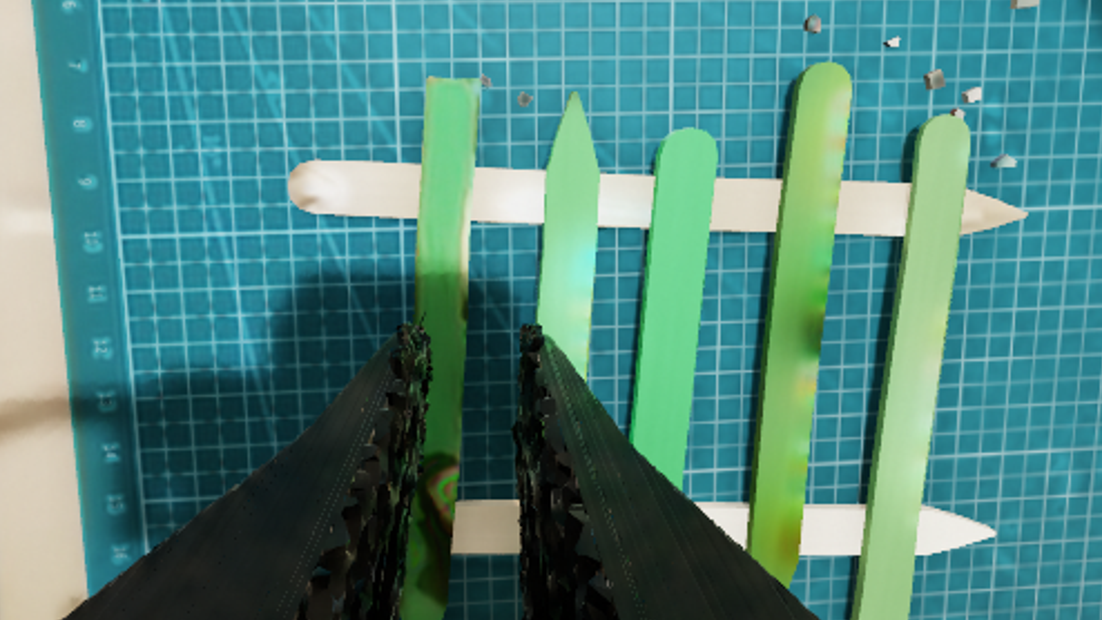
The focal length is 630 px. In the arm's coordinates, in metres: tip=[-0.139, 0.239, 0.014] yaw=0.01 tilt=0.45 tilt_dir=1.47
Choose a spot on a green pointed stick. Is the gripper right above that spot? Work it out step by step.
Green pointed stick: pixel (561, 253)
Going straight down, the gripper lands at: (469, 329)
Offset right in the image ~ 0.015 m
Offset up in the image ~ 0.016 m
Image right, in the arm's axes = (cos(yaw), sin(yaw)) = (cos(0.01), sin(0.01)) = (1.000, 0.010)
Image up, in the arm's axes = (-sin(yaw), cos(yaw)) = (-0.010, 1.000)
Move = offset right * image right + offset up * image up = 0.015 * (1.000, 0.010) + 0.016 * (-0.010, 1.000) = (0.015, 0.016) m
New position = tip + move = (-0.139, 0.239) + (0.015, 0.016) = (-0.124, 0.255) m
Length of the move = sqrt(0.015**2 + 0.016**2) = 0.022 m
Lined up (within 0.02 m)? 0.022 >= 0.02, so no
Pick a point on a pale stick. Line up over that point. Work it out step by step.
Pale stick: pixel (306, 183)
Going straight down, the gripper lands at: (469, 329)
Offset right in the image ~ -0.030 m
Offset up in the image ~ 0.025 m
Image right, in the arm's axes = (cos(yaw), sin(yaw)) = (cos(0.01), sin(0.01)) = (1.000, 0.010)
Image up, in the arm's axes = (-sin(yaw), cos(yaw)) = (-0.010, 1.000)
Move = offset right * image right + offset up * image up = -0.030 * (1.000, 0.010) + 0.025 * (-0.010, 1.000) = (-0.030, 0.025) m
New position = tip + move = (-0.139, 0.239) + (-0.030, 0.025) = (-0.169, 0.264) m
Length of the move = sqrt((-0.030)**2 + 0.025**2) = 0.039 m
Lined up before the move (within 0.02 m)? 0.039 >= 0.02, so no
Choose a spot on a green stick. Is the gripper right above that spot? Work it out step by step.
Green stick: pixel (784, 398)
Going straight down, the gripper lands at: (469, 329)
Offset right in the image ~ 0.059 m
Offset up in the image ~ -0.011 m
Image right, in the arm's axes = (cos(yaw), sin(yaw)) = (cos(0.01), sin(0.01)) = (1.000, 0.010)
Image up, in the arm's axes = (-sin(yaw), cos(yaw)) = (-0.010, 1.000)
Move = offset right * image right + offset up * image up = 0.059 * (1.000, 0.010) + (-0.011) * (-0.010, 1.000) = (0.059, -0.010) m
New position = tip + move = (-0.139, 0.239) + (0.059, -0.010) = (-0.080, 0.229) m
Length of the move = sqrt(0.059**2 + (-0.010)**2) = 0.060 m
Lined up (within 0.02 m)? 0.060 >= 0.02, so no
